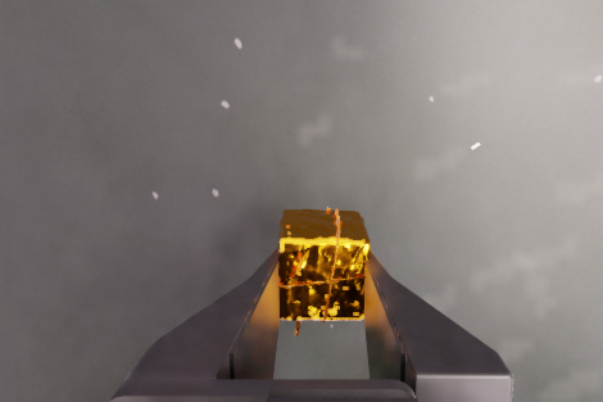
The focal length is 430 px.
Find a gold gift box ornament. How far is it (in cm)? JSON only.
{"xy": [332, 266], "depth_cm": 15.1}
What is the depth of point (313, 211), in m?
0.177
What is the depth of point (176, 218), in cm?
23.7
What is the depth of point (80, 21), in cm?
21.9
